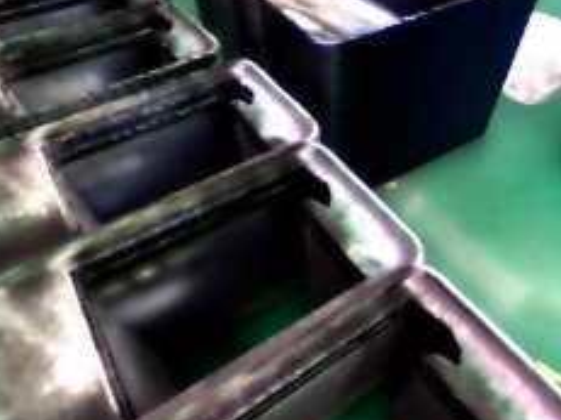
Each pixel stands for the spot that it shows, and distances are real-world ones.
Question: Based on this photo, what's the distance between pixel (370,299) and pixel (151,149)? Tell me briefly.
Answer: approx 15.5 centimeters

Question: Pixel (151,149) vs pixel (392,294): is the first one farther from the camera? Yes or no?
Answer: Yes

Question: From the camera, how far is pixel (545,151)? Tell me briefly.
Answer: About 29.9 centimeters.

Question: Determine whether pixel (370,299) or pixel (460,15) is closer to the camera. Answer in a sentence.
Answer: Pretty sure it's pixel (370,299).

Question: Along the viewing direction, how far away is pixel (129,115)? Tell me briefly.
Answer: Looks like 21.1 centimeters.

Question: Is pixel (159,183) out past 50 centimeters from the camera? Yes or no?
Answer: No

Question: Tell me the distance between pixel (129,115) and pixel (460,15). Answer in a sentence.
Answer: The distance is about 18.6 centimeters.

